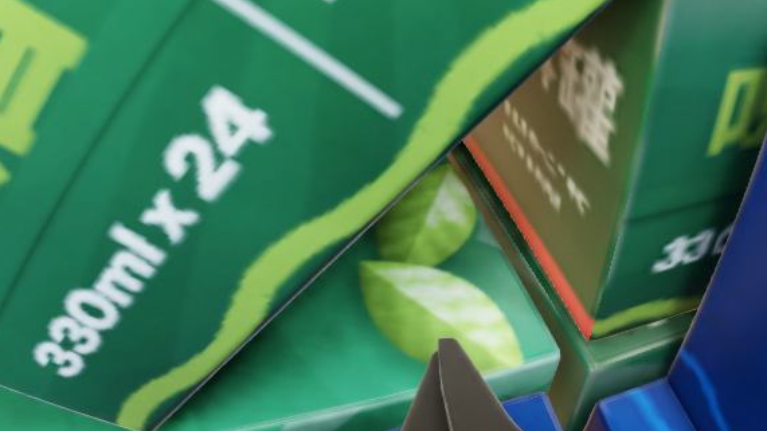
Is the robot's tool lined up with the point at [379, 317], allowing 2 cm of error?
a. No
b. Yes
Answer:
a.
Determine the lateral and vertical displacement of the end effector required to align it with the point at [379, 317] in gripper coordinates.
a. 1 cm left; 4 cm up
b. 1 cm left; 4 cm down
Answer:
b.
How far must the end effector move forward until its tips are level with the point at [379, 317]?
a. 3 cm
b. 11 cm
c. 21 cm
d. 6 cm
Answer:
d.
